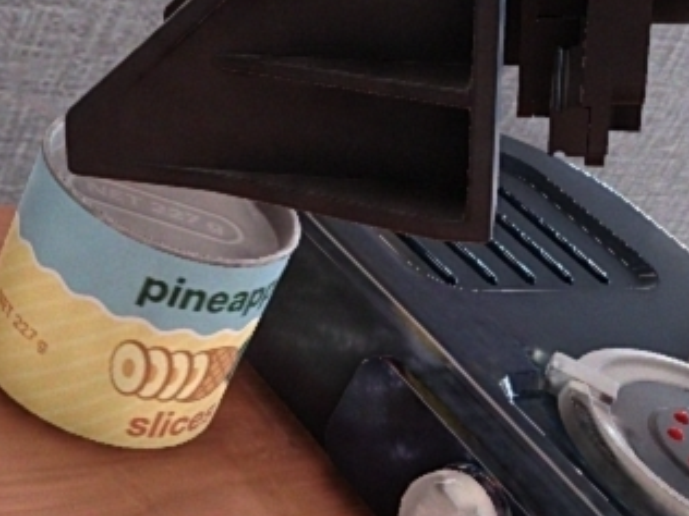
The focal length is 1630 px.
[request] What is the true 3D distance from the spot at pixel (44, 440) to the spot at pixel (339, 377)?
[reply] 8.0 cm
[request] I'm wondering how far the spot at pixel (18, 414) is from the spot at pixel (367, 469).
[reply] 8.7 cm
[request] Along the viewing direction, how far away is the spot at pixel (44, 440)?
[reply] 37.6 cm
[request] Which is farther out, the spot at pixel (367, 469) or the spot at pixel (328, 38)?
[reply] the spot at pixel (367, 469)
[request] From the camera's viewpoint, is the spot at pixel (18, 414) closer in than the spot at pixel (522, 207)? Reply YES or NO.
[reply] YES
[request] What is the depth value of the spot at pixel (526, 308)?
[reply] 43.7 cm
